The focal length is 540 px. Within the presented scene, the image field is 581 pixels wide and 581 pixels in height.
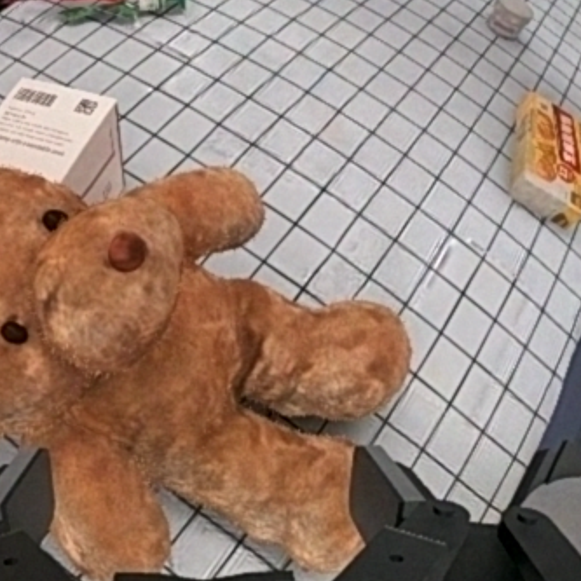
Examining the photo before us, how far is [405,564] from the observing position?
7.6 cm

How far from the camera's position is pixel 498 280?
48.8 cm

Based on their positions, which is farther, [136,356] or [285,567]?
[285,567]

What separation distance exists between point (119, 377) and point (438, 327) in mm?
294

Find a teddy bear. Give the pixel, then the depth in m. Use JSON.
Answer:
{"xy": [124, 356], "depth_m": 0.203}

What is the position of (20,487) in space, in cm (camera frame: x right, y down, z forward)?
(-6.1, 4.3, 10.6)

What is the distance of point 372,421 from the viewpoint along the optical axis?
0.409 metres

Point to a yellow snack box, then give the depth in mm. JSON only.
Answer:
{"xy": [562, 152], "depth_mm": 534}

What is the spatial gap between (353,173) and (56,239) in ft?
1.148

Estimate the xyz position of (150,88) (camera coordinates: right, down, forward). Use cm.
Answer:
(-12.9, -20.5, 50.3)

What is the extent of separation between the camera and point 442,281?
0.473 meters

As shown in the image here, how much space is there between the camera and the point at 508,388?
1.464ft

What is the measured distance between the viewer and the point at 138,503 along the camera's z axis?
0.821ft

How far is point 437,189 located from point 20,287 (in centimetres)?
41.3

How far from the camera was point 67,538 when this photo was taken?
23.7 centimetres

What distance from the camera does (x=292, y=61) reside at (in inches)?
21.70

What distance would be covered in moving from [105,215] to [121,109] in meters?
0.331

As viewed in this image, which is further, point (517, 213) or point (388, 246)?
point (517, 213)

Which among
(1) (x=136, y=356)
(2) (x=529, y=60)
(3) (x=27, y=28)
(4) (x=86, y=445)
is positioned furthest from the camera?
(2) (x=529, y=60)
